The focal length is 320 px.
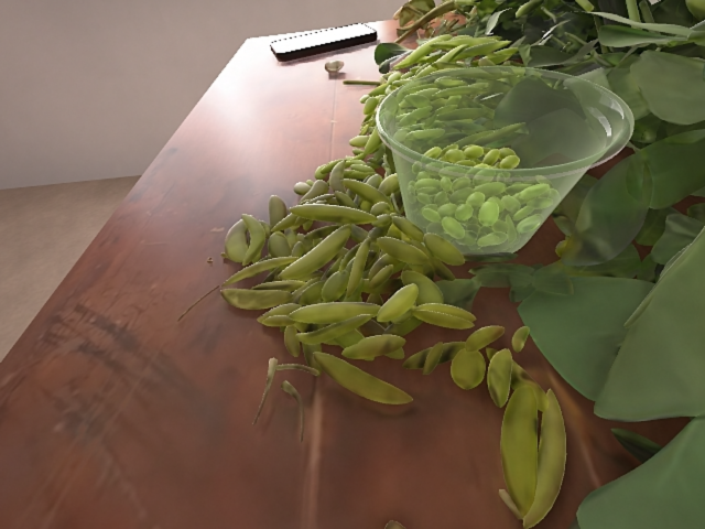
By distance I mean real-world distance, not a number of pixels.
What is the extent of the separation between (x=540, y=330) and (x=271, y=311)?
133 millimetres

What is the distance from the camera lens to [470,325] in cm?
14.5

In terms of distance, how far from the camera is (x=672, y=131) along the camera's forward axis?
0.163 metres

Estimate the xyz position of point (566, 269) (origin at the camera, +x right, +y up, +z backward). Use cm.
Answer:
(11.5, -0.3, -17.4)

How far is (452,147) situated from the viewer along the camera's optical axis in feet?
0.706

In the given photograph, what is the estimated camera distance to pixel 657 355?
0.116 meters

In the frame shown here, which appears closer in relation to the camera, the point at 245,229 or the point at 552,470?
the point at 552,470

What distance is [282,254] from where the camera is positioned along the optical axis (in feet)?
0.626

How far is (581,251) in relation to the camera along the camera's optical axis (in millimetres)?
166

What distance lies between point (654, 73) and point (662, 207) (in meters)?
0.064

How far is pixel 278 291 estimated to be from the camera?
18.1 cm

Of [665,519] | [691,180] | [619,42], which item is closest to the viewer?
[665,519]

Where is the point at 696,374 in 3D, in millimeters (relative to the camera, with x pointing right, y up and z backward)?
(112, -36, -105)

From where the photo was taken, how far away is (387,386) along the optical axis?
0.139 meters

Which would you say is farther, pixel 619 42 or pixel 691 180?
pixel 619 42

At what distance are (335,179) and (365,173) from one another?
0.034 metres

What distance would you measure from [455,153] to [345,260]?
110 millimetres
